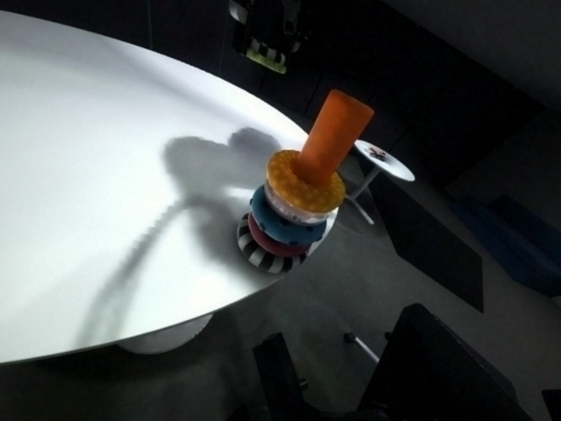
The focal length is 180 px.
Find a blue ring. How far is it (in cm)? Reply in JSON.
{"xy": [291, 231], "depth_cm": 17.9}
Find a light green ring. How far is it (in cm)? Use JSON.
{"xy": [277, 67], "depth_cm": 21.6}
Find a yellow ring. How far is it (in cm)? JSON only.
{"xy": [292, 196], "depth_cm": 15.5}
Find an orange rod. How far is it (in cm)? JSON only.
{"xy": [334, 136], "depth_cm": 14.2}
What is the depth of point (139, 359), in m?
0.81
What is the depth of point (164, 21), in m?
1.35
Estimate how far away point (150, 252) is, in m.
0.19
